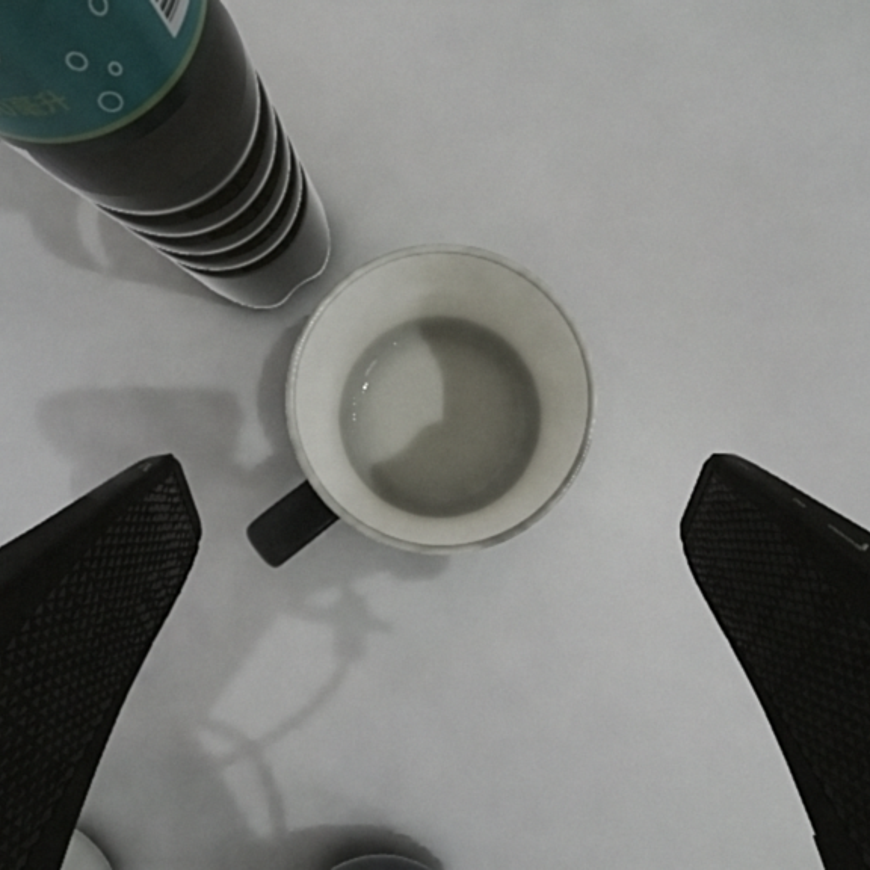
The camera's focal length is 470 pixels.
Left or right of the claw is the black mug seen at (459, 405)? right
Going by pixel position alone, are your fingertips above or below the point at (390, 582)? above
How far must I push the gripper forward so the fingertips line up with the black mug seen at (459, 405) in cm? 10.7
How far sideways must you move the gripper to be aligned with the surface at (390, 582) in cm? 2.1 to the left
